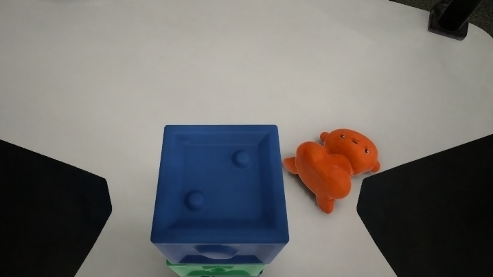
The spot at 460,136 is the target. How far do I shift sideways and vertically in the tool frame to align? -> 250 mm right, 86 mm down
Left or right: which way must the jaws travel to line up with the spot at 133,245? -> left
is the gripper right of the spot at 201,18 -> yes
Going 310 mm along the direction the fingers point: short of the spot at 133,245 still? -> no
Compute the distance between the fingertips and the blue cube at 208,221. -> about 37 mm
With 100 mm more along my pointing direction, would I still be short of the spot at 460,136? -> yes
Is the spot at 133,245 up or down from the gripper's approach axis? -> down
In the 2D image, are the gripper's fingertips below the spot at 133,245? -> no
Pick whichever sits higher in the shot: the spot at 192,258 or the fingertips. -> the fingertips
